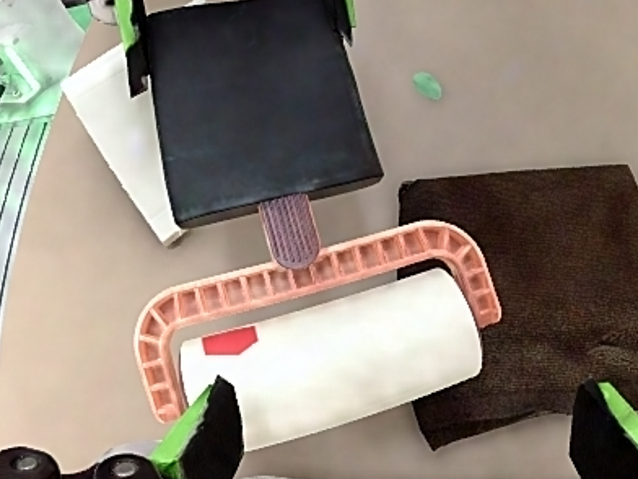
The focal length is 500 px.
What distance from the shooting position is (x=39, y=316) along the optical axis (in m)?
0.294

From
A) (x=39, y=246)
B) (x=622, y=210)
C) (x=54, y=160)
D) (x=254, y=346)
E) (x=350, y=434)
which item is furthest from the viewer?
(x=54, y=160)

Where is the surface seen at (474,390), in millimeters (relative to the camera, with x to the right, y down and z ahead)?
(76, 79, 239)

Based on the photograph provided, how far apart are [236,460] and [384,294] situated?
83 millimetres

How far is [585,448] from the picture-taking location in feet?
0.329

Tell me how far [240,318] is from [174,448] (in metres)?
0.192

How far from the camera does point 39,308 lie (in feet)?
0.974

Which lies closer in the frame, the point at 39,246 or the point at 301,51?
the point at 301,51

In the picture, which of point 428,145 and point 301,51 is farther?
point 428,145

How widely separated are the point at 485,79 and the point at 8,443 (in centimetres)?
41.8

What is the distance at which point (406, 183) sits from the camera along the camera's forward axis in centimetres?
30.7

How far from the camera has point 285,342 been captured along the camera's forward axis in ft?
0.545

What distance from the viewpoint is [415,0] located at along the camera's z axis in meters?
0.401

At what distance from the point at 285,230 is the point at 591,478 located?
128 mm

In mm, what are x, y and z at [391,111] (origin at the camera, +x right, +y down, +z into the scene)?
(51, -90, 342)

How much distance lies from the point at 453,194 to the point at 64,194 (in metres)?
0.274

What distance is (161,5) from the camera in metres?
0.436

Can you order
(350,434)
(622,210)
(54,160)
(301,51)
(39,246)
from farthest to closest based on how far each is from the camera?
(54,160) > (39,246) > (622,210) > (350,434) > (301,51)

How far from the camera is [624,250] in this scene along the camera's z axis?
10.28 inches

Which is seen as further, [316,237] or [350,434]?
[350,434]

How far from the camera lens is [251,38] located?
7.43 inches

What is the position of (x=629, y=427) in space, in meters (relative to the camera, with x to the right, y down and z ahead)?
(0.061, 0.042, 0.084)

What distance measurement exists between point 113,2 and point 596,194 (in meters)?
0.288
